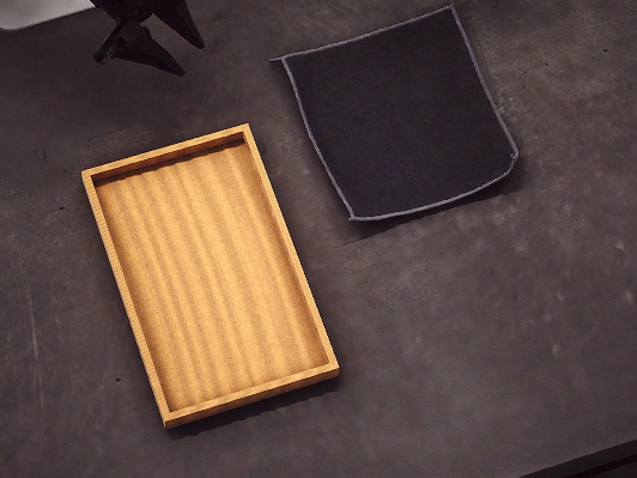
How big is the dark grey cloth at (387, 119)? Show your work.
True span ≈ 22.2 cm
Endpoints: (316, 151), (482, 77)
Span in pixels = √((482 − 316)² + (151 − 77)²) = 182 px
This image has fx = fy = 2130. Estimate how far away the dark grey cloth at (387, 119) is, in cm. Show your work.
Distance = focal length × true span / span in pixels = 2130 × 22.2 / 182 = 259.8 cm
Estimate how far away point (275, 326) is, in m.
2.37
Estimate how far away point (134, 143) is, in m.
2.47
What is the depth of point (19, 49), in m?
2.52
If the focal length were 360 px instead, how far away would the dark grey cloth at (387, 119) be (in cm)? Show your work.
Distance = focal length × true span / span in pixels = 360 × 22.2 / 182 = 43.9 cm
